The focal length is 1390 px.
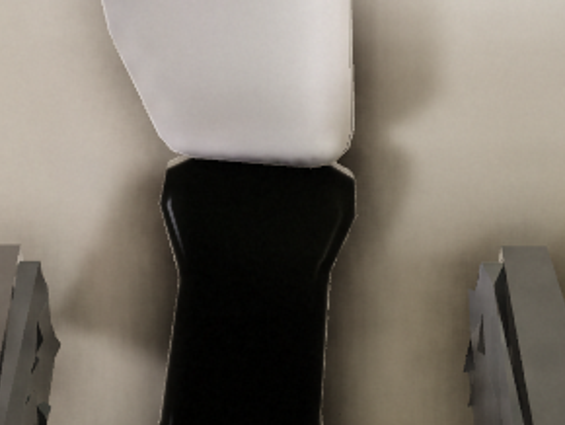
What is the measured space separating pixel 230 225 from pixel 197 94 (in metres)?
0.015

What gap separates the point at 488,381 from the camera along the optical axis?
12.8 cm

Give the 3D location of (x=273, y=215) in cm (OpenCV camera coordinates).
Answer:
(-0.1, 0.0, 14.1)

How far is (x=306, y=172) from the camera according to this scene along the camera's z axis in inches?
5.52

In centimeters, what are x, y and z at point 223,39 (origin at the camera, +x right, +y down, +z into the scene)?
(-0.6, -1.6, 13.3)

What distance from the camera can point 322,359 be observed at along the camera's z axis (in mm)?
145

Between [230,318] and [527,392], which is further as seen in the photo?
[230,318]

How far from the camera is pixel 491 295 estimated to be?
0.131 metres

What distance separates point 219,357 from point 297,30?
35 mm

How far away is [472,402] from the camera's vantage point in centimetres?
13.6

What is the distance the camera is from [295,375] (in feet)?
0.473

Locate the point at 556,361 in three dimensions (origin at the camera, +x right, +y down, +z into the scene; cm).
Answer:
(2.4, 1.3, 12.4)

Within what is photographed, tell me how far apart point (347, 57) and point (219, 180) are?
0.060 ft

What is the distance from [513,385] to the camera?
12.3cm

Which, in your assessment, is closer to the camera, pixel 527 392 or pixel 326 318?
pixel 527 392

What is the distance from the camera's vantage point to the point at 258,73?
0.133 metres

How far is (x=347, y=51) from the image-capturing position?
0.441 feet

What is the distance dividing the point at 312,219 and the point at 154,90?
0.83 inches

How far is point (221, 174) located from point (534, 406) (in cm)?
3.9
